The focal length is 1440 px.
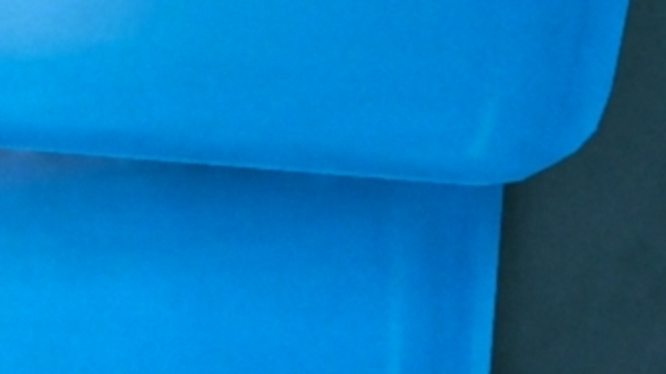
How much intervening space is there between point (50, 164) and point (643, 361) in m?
0.082

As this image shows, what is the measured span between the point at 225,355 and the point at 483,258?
31 millimetres

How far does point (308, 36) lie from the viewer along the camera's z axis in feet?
0.358

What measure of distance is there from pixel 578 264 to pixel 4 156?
0.073 metres

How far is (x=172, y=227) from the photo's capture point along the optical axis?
0.460ft

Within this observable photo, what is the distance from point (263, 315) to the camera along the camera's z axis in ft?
0.475

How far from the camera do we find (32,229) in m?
0.139

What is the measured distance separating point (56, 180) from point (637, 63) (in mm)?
68

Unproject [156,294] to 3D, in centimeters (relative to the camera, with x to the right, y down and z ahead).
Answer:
(-1.8, 1.1, 14.3)

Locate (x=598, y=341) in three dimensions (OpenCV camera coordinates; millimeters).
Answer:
(32, 19, 178)

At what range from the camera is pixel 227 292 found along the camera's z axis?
143 mm

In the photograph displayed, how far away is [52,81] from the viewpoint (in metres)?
0.108

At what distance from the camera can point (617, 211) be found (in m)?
0.172

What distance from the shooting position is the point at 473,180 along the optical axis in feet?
0.388

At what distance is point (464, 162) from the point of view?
0.116 meters

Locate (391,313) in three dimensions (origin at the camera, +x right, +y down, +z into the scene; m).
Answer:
(0.006, 0.013, 0.146)
